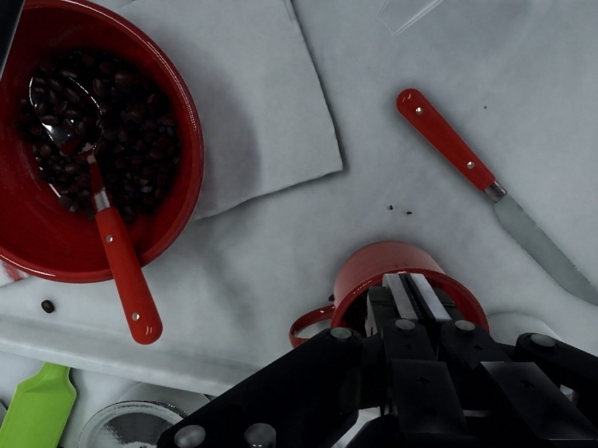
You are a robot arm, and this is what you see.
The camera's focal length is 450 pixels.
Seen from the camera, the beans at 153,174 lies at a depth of 12.0 inches.
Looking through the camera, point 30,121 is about 11.4 inches away.
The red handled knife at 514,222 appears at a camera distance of 12.2 inches.
